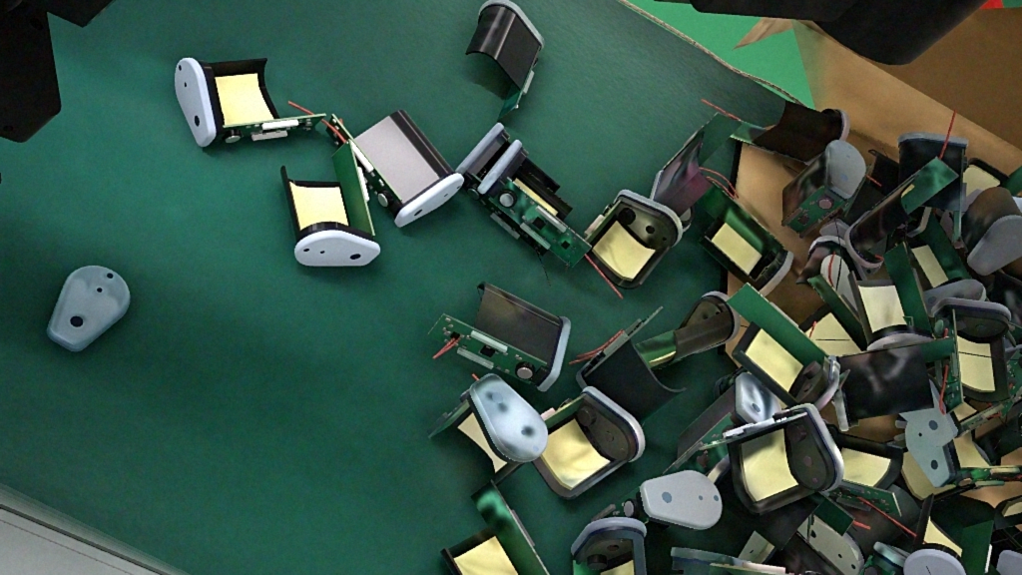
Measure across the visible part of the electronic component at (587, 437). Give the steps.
True size: about 4.5 cm
Endpoints: (536, 470), (627, 412)
Size in the image = sqrt((627 - 536)^2 + (470 - 412)^2) = 108 px
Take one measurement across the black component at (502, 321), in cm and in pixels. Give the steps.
True size: about 3.2 cm
Endpoints: (489, 368), (511, 294)
Size in the image = sqrt((511 - 489)^2 + (368 - 294)^2) = 77 px
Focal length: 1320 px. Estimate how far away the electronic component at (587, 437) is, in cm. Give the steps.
Distance = focal length * true size / size in the image = 1320 * 4.5 / 108 = 55.0 cm
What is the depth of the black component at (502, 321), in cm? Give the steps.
Distance = focal length * true size / size in the image = 1320 * 3.2 / 77 = 54.9 cm
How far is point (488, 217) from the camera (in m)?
0.59
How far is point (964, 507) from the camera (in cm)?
64.1
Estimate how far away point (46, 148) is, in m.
0.50
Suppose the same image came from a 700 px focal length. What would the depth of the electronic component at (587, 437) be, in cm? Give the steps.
Distance = focal length * true size / size in the image = 700 * 4.5 / 108 = 29.2 cm
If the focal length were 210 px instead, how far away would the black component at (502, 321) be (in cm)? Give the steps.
Distance = focal length * true size / size in the image = 210 * 3.2 / 77 = 8.7 cm
